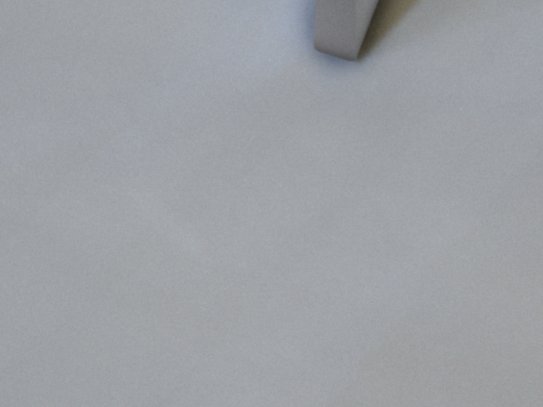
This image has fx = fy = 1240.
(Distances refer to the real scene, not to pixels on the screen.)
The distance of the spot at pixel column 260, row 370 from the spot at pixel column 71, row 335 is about 1 in.
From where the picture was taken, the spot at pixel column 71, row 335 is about 7 in away.
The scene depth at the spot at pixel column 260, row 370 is 7 in.
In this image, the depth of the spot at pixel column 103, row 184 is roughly 7 in.
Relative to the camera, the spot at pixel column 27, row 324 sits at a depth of 7 in.
